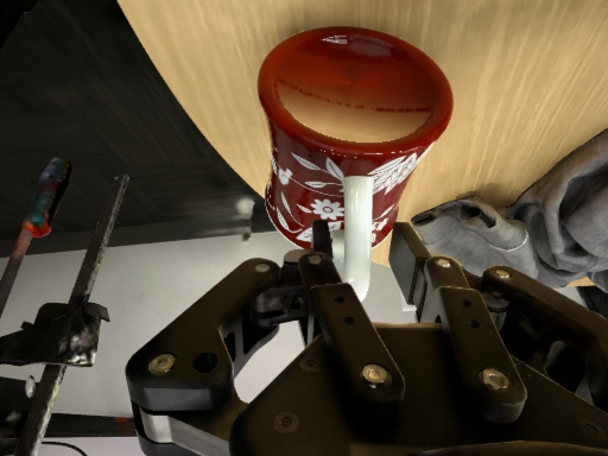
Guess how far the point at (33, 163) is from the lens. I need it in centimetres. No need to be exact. It's roughly 140cm from the lens.
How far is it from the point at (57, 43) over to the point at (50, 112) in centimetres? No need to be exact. About 29cm apart.
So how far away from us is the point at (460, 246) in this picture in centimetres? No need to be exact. Roughly 39cm from the viewpoint.
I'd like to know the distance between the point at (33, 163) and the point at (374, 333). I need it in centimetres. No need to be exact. Just about 172cm.
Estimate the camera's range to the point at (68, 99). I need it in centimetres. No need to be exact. 114cm.
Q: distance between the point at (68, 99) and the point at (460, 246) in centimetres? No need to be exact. It comes to 126cm.
